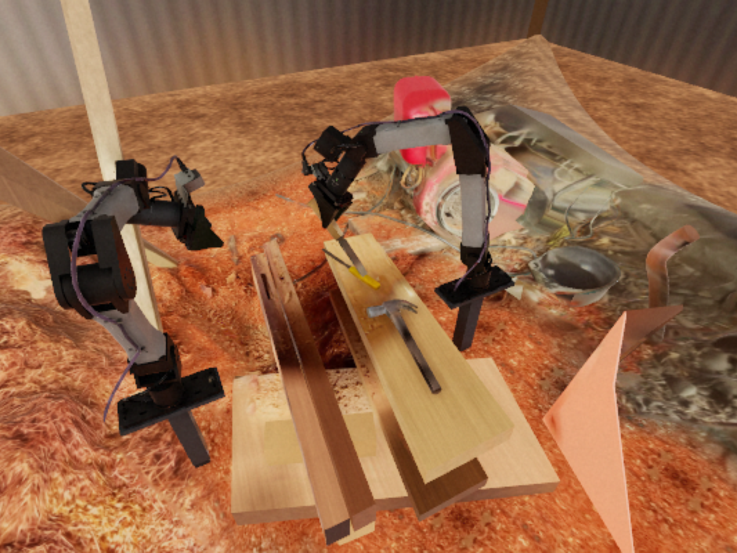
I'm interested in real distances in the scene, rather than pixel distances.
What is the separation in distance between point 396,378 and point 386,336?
0.404 ft

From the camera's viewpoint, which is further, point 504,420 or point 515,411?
point 515,411

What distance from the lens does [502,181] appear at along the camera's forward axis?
1.539 metres

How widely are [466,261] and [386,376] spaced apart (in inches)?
13.93

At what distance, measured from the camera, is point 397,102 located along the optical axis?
4.931 feet

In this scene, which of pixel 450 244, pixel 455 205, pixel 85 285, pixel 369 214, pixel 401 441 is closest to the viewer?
pixel 85 285

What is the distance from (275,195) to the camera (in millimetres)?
2046

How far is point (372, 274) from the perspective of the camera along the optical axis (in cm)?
124.0

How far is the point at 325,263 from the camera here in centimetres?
167.0

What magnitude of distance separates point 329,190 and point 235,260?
28.03 inches

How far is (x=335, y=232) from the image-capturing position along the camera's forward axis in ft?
3.804

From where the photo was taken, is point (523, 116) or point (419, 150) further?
point (523, 116)

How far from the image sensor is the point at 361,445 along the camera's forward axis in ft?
3.241

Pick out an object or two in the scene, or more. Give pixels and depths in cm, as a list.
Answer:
- pale wide wooden board (443, 443): 85.8 cm
- wooden block (404, 241): 166.4 cm
- dark rounded bowl (593, 274): 157.3 cm
- pale wooden post (105, 147): 100.9 cm

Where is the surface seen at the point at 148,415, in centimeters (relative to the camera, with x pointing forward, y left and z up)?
(86.3, 44.7, -28.2)

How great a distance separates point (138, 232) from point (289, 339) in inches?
18.49

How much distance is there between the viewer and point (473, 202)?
1.008 m

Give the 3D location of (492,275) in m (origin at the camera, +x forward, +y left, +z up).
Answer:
(1.205, -0.343, 0.002)
